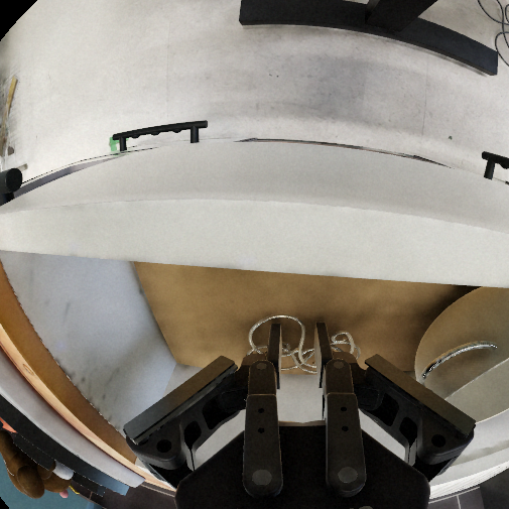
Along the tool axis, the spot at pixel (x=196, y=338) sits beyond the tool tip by five millimetres.
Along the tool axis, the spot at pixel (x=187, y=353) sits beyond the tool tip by twelve millimetres.
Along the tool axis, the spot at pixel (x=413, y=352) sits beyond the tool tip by twelve millimetres.
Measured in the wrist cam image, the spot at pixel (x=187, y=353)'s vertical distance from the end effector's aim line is thirty millimetres down.
